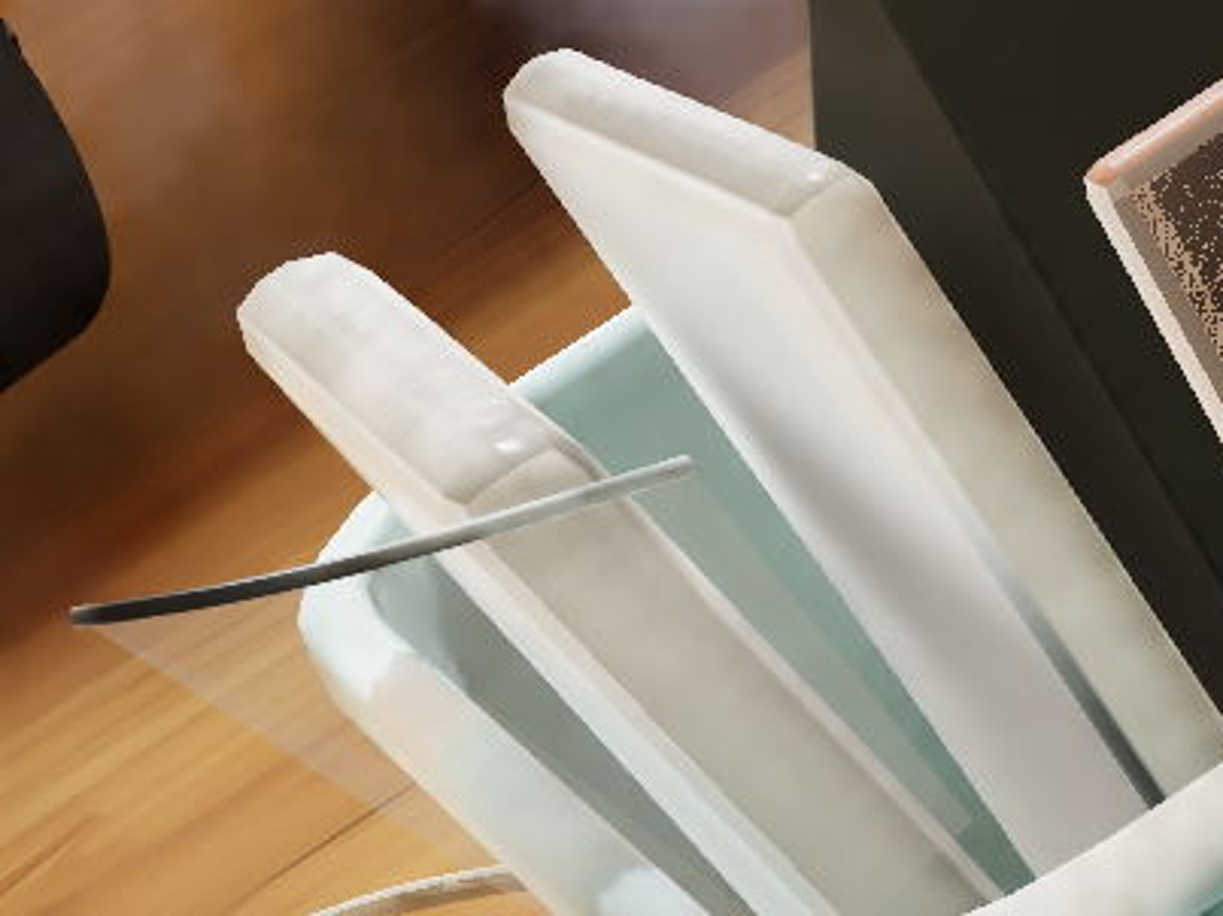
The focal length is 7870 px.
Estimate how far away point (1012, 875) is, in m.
1.34
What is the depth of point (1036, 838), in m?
1.24
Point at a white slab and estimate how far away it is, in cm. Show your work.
Position in the image: (687, 705)
Endpoints: (458, 864), (697, 479)
Span in pixels = sqrt((697 - 458)**2 + (864 - 479)**2) = 453 px
Real span ~ 6.5 cm
Depth = focal length * real span / span in pixels = 7870 * 6.5 / 453 = 112.9 cm
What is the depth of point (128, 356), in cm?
206.3
